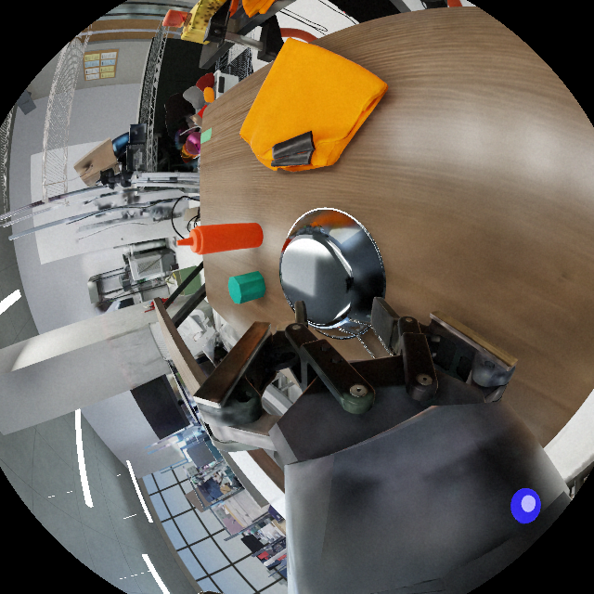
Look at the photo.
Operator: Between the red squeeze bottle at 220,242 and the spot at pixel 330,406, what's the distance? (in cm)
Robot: 23.1
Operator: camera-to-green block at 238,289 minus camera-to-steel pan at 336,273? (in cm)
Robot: 11.1
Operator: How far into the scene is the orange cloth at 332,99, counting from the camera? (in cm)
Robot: 14.9
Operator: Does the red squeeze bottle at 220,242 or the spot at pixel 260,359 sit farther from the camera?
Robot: red squeeze bottle at 220,242
